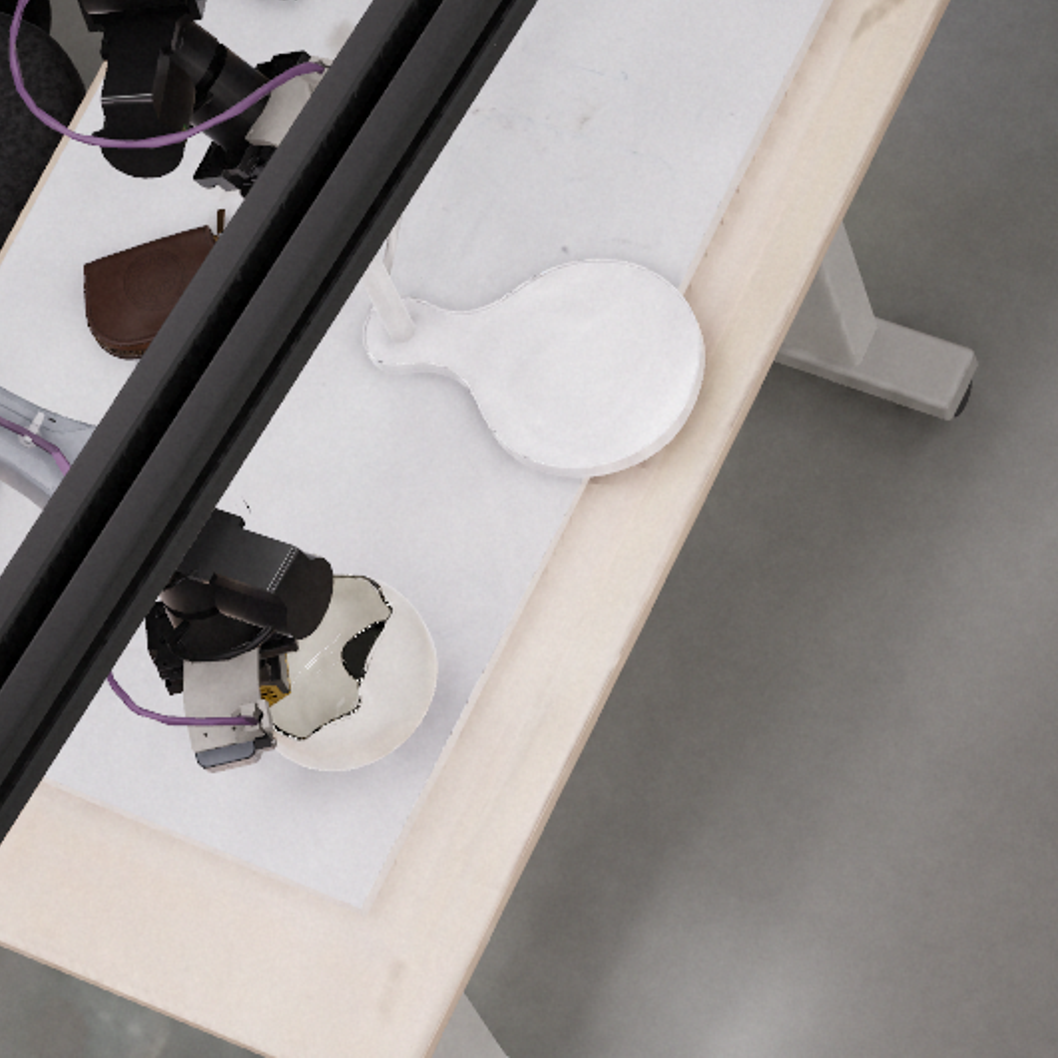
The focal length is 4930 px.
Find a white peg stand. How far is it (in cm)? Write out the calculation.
Location: (580, 381)
Edge pixels: (364, 322), (699, 390)
Size in pixels = √((699 − 364)² + (390 − 322)²) = 342 px
Actual size ≈ 26.0 cm
Distance = focal length × actual size ÷ size in pixels = 4930 × 26.0 ÷ 342 = 374.8 cm
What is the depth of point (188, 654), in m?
3.275
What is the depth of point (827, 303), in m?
4.040
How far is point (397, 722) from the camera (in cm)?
337.5
